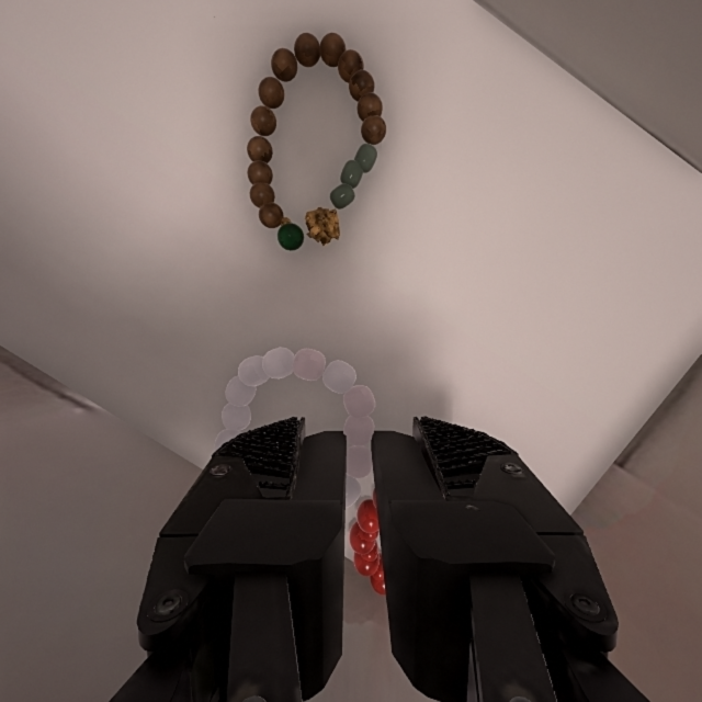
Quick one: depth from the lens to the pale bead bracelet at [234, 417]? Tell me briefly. Approximately 0.145 meters.
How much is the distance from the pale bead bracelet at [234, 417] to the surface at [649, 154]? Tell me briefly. Approximately 0.196 meters.
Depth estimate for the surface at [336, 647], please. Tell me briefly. Around 0.067 meters.
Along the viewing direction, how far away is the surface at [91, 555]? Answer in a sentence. I'd say 0.103 meters.
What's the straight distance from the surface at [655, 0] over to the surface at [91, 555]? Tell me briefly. ~0.231 meters
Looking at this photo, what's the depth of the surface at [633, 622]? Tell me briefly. Around 0.121 meters.
